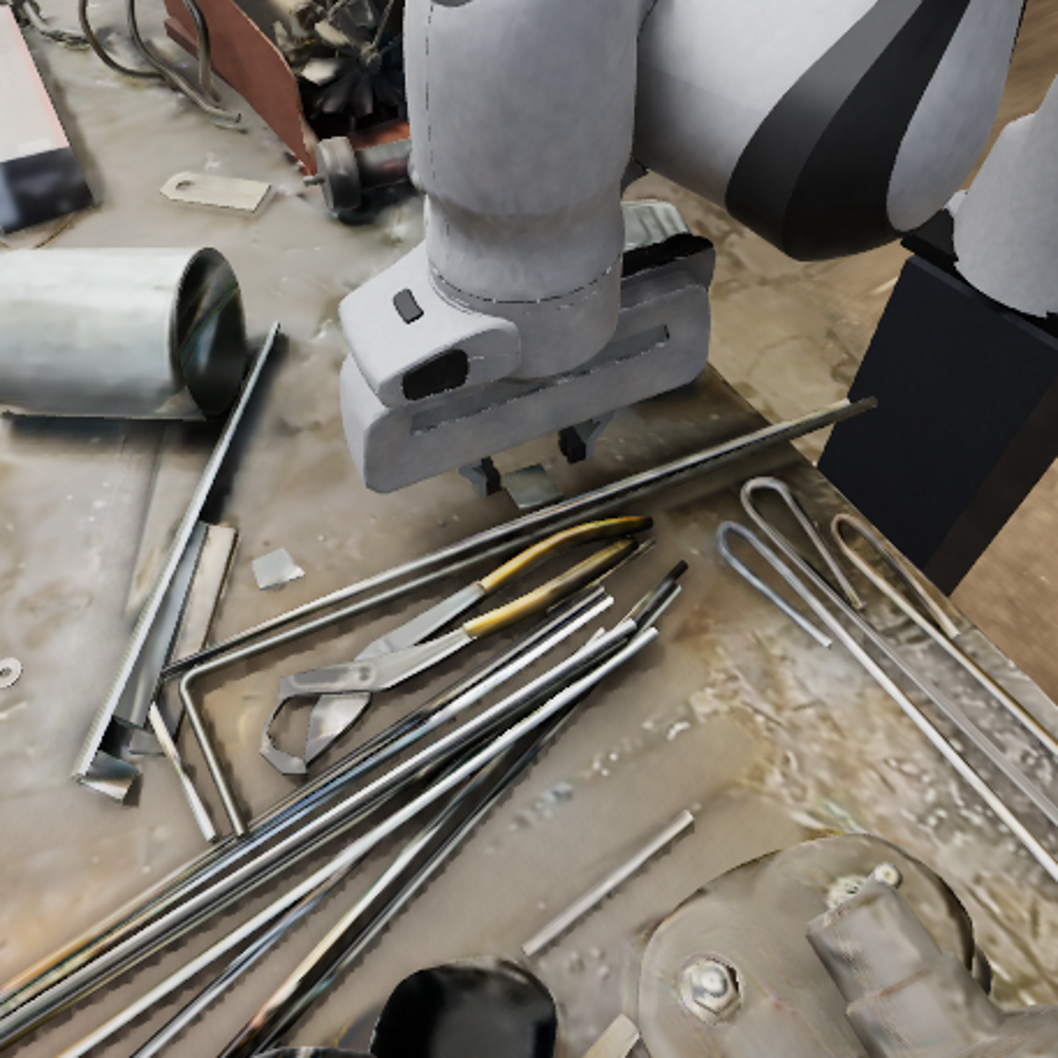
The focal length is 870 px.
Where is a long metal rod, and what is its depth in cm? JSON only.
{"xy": [765, 554], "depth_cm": 48.0}
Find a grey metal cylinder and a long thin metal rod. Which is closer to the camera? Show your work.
Grey metal cylinder: pixel (147, 334), depth: about 51.0 cm
Long thin metal rod: pixel (204, 873), depth: about 40.5 cm
Compare the depths: 40.5 < 51.0
Closer to the camera: long thin metal rod
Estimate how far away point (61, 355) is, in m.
0.525
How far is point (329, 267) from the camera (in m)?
0.681
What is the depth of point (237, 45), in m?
0.773
